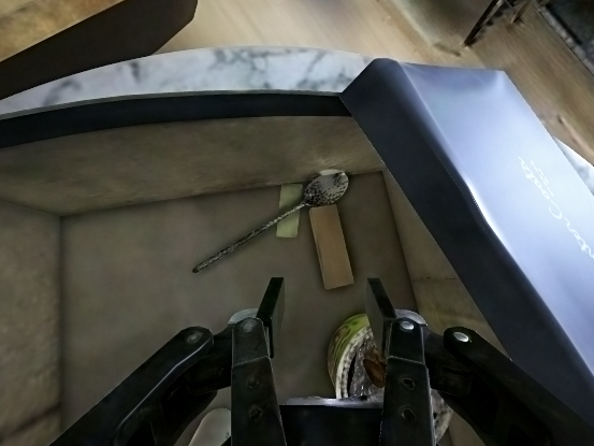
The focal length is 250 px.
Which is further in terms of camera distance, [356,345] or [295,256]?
[295,256]

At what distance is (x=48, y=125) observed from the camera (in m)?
0.14

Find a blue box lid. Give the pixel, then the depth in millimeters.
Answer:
[455,149], 116 millimeters

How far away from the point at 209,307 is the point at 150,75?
242mm

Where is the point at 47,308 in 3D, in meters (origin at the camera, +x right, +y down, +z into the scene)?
(-0.184, 0.064, 0.210)

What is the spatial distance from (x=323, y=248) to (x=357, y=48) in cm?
135.6

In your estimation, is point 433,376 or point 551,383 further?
point 551,383

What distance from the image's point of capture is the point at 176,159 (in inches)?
7.37

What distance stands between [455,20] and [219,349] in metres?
1.93

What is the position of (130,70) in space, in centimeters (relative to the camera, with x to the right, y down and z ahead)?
(-16.7, -15.7, 27.0)

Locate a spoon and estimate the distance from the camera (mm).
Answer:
[318,196], 250 mm

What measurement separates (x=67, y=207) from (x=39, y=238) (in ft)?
0.09

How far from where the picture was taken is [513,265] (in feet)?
0.34

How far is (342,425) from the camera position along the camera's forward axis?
6.5cm

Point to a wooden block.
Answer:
(326, 250)

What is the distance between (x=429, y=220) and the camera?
0.13m

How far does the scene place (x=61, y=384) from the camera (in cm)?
21.1

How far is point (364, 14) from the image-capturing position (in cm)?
124.5

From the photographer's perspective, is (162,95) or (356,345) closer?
(162,95)

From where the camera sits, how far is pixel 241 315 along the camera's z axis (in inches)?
4.56
